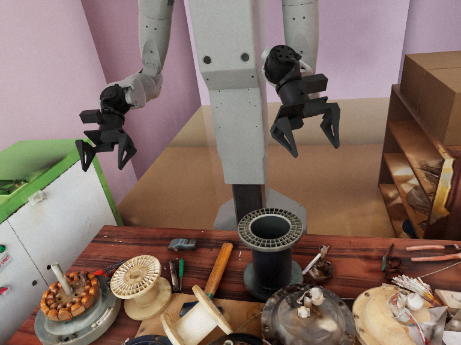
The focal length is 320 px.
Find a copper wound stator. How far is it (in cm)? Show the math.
Location: (68, 293)
Opposite edges: (62, 320), (77, 271)
Span in pixels = √((77 - 62)² + (320 - 271)²) = 51 px
Physical span ≈ 12.3 cm
Depth = focal length × physical span / span in pixels = 320 × 12.3 / 51 = 77.2 cm
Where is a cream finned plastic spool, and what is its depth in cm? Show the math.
Location: (131, 286)
Opposite edges: (126, 261), (159, 312)
Span in pixels = √((159 - 126)² + (312 - 261)²) = 61 px
Physical span ≈ 15.3 cm
Depth = focal length × physical span / span in pixels = 320 × 15.3 / 61 = 80.3 cm
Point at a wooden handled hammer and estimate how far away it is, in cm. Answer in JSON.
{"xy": [213, 281], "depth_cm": 81.0}
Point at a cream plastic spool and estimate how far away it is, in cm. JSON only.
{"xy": [196, 320], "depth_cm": 62.9}
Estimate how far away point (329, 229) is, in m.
2.084
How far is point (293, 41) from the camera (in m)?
1.009
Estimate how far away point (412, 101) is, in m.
1.675
